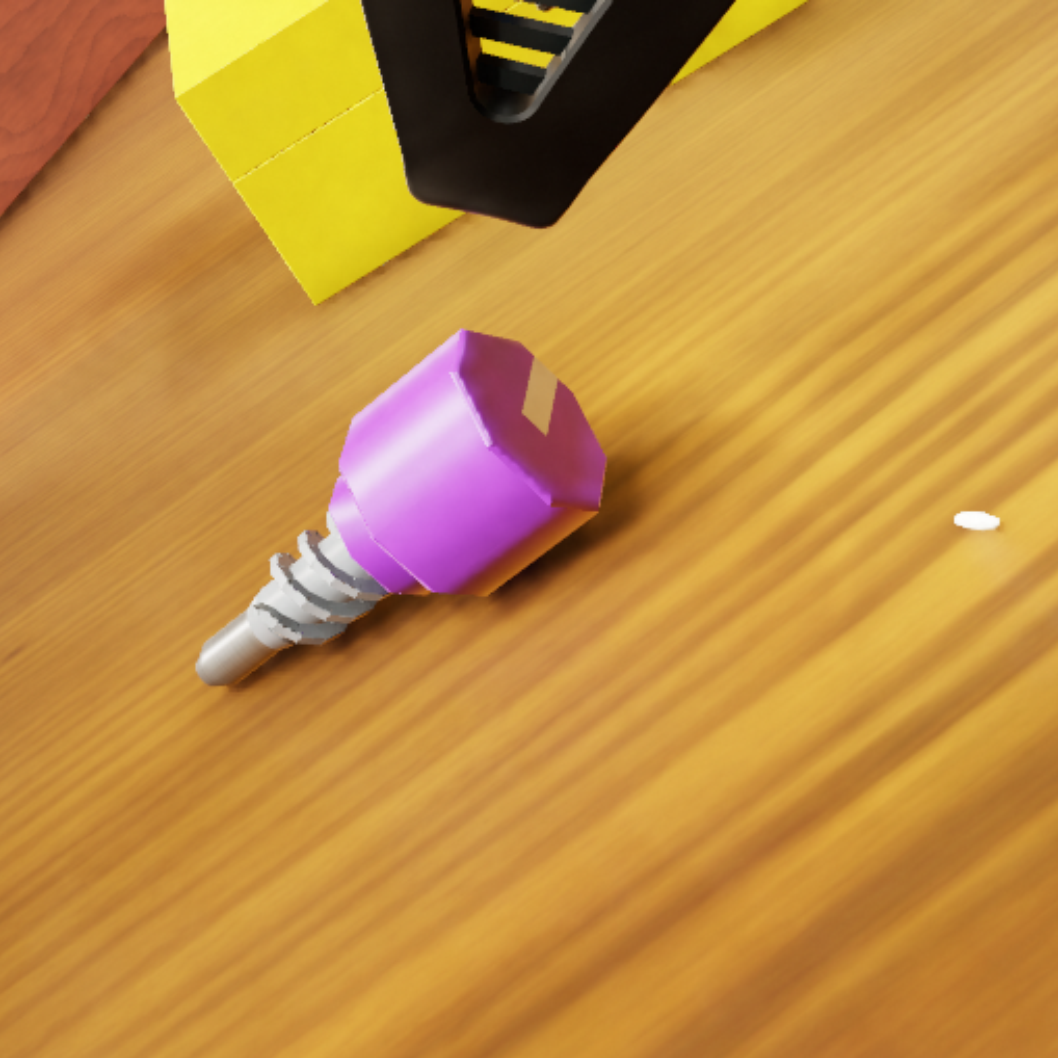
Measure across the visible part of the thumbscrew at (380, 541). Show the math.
Real size ≈ 5.8 cm
Edges: (207, 683), (568, 388)
Size in pixels = √((568 − 207)² + (683 − 388)²) = 466 px
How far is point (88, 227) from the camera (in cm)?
52.3
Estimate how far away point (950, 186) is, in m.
0.330
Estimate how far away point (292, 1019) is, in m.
0.264
